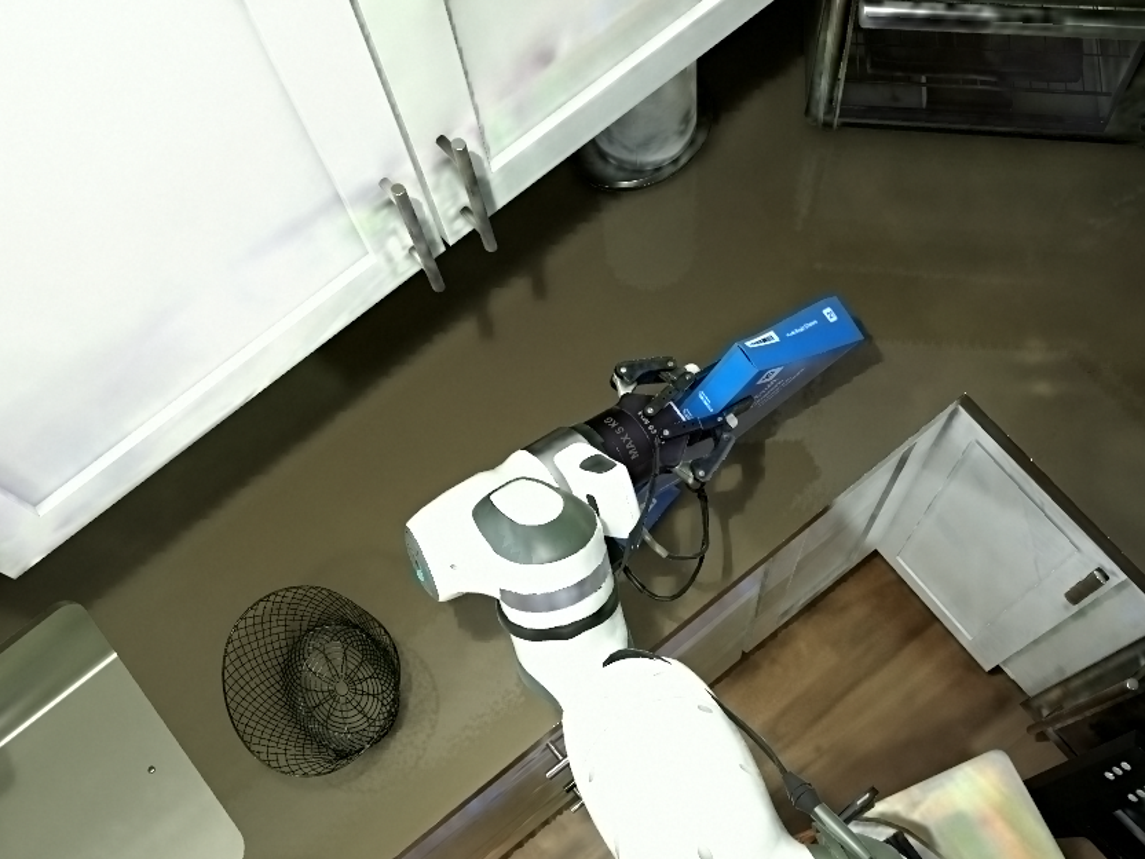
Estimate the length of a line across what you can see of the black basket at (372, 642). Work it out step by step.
Actual size: about 20.5 cm
Edges: (253, 604), (363, 751)
Size in the image = sqrt((363 - 253)^2 + (751 - 604)^2) = 184 px
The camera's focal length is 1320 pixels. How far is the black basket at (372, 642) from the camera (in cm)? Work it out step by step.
Distance = focal length * actual size / size in the image = 1320 * 20.5 / 184 = 147.1 cm
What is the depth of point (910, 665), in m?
2.324
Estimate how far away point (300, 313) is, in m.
1.052
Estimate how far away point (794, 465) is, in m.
1.495
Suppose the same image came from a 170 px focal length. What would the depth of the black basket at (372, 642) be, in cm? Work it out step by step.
Distance = focal length * actual size / size in the image = 170 * 20.5 / 184 = 18.9 cm
